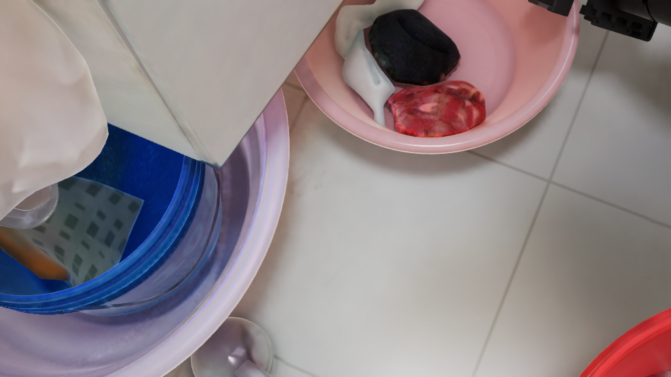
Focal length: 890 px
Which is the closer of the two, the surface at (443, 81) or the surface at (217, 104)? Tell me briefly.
Looks like the surface at (217, 104).
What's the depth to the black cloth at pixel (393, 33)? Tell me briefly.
That's 40.6 in.
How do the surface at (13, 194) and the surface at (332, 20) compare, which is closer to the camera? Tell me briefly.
The surface at (13, 194), it seems.
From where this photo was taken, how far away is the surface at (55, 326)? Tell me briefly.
Approximately 39.3 in.
